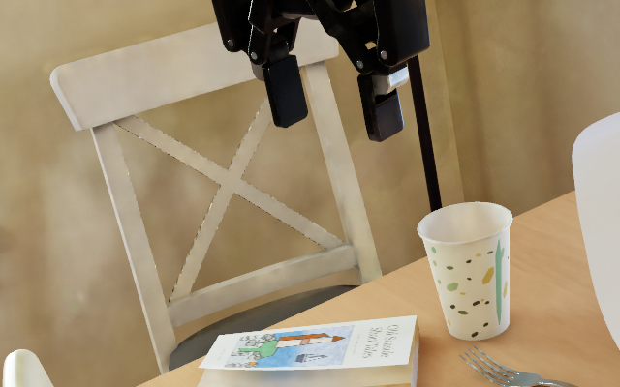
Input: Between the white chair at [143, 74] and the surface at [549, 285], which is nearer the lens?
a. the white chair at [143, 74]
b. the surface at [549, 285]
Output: b
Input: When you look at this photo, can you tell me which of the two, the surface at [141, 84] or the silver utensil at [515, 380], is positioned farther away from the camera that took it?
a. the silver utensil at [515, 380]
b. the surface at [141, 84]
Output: b
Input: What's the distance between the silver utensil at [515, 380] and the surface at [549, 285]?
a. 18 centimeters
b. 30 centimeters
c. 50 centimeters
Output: a
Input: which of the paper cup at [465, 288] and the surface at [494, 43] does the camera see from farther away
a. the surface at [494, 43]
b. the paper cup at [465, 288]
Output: a
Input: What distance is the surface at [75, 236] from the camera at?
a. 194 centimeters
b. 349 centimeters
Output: a
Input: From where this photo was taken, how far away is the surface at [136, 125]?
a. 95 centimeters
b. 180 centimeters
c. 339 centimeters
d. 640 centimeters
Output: b
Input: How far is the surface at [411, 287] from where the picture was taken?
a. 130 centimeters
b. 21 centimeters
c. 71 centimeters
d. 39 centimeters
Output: a
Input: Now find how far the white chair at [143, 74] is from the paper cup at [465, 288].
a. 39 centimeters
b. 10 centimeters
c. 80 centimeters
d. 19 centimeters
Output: c
